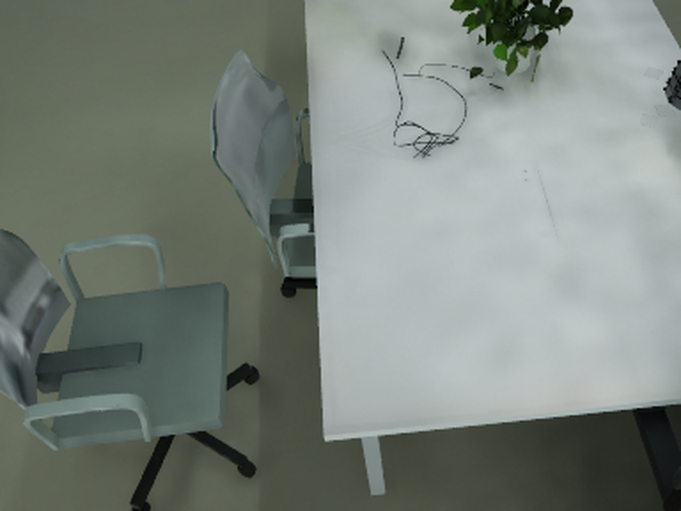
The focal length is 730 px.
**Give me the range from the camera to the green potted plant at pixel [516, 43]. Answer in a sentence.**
The z-distance from the camera to the green potted plant at pixel [516, 43] is 221 centimeters.

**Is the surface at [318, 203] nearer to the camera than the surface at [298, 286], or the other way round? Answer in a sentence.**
Comparing how far the surface at [298, 286] and the surface at [318, 203] are from the camera, the nearer is the surface at [318, 203].

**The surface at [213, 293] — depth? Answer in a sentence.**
Seen from the camera, the surface at [213, 293] lies at a depth of 220 centimeters.

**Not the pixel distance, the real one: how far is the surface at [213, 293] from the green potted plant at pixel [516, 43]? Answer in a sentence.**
The straight-line distance between the surface at [213, 293] and the green potted plant at pixel [516, 43] is 118 centimeters.

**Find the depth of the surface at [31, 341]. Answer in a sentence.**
Looking through the camera, the surface at [31, 341] is about 205 centimeters away.

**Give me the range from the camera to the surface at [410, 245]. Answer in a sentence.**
Seen from the camera, the surface at [410, 245] lies at a depth of 190 centimeters.

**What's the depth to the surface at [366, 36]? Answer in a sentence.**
The surface at [366, 36] sits 250 centimeters from the camera.

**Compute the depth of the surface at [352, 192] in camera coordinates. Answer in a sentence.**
The depth of the surface at [352, 192] is 204 centimeters.

